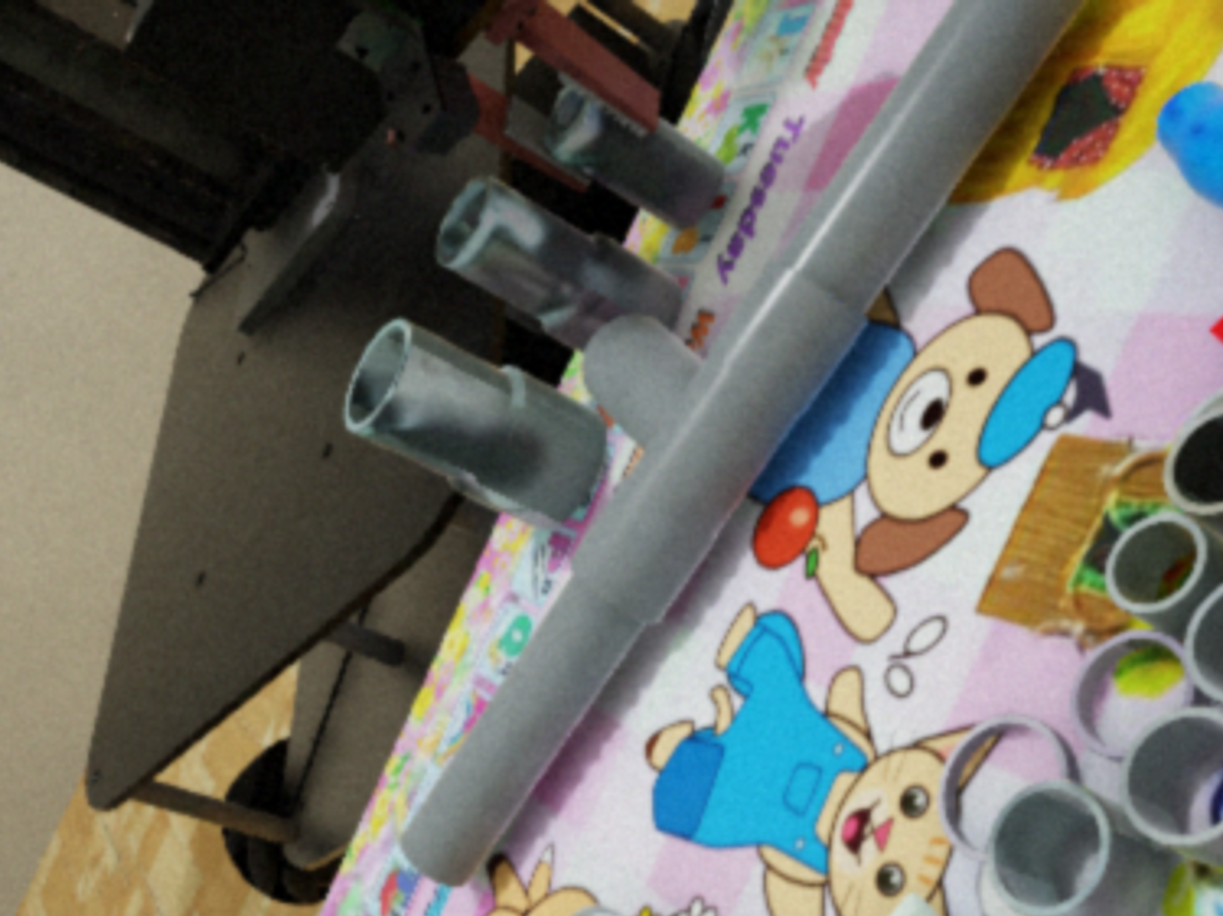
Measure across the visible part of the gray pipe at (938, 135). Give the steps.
Physical span ≈ 3.1 cm
Edge pixels: (887, 99), (972, 159)
Span in pixels = sqrt((972 - 887)^2 + (159 - 99)^2) = 104 px
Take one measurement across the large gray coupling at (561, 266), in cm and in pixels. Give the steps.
Physical span ≈ 3.7 cm
Edge pixels: (533, 315), (583, 231)
Span in pixels = sqrt((583 - 533)^2 + (315 - 231)^2) = 98 px
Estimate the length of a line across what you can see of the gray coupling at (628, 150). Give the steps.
Physical span ≈ 7.2 cm
Edge pixels: (554, 105), (714, 202)
Span in pixels = sqrt((714 - 554)^2 + (202 - 105)^2) = 187 px
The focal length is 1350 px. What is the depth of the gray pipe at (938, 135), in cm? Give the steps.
Depth = focal length * physical span / span in pixels = 1350 * 3.1 / 104 = 40.2 cm
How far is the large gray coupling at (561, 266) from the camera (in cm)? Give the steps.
Depth = focal length * physical span / span in pixels = 1350 * 3.7 / 98 = 51.0 cm
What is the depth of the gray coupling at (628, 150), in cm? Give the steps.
Depth = focal length * physical span / span in pixels = 1350 * 7.2 / 187 = 52.0 cm
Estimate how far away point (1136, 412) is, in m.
0.34
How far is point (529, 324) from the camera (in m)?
1.05
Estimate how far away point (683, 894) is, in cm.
41.6
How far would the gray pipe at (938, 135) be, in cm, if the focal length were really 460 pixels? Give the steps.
Depth = focal length * physical span / span in pixels = 460 * 3.1 / 104 = 13.7 cm
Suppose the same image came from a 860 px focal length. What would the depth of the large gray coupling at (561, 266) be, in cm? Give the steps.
Depth = focal length * physical span / span in pixels = 860 * 3.7 / 98 = 32.5 cm
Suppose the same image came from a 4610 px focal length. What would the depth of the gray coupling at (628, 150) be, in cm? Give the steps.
Depth = focal length * physical span / span in pixels = 4610 * 7.2 / 187 = 177.5 cm
